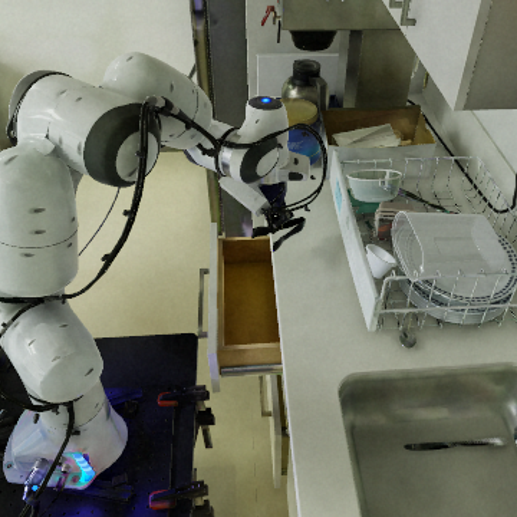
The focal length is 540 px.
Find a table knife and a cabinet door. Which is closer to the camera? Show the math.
Table knife: at (474, 441), depth ≈ 115.6 cm
Cabinet door: at (445, 32), depth ≈ 97.3 cm
Compare the depths: 97.3 < 115.6
Answer: cabinet door
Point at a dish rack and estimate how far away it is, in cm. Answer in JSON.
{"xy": [358, 252], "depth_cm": 120.1}
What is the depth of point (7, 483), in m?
1.02
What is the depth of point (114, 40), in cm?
276.0
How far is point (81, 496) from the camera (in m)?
1.01
